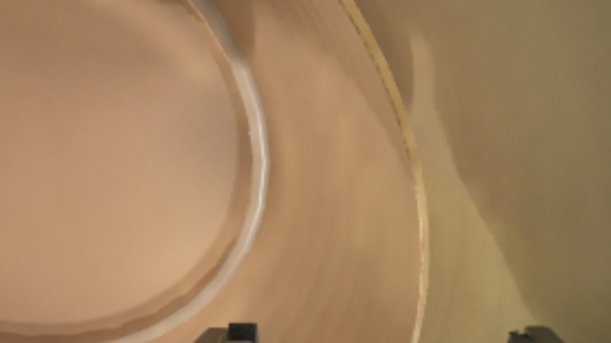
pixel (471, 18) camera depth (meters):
0.093
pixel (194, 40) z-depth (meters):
0.128
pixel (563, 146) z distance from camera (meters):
0.087
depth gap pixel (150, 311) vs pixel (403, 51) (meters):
0.037
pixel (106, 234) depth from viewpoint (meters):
0.145
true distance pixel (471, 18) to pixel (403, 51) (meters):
0.022
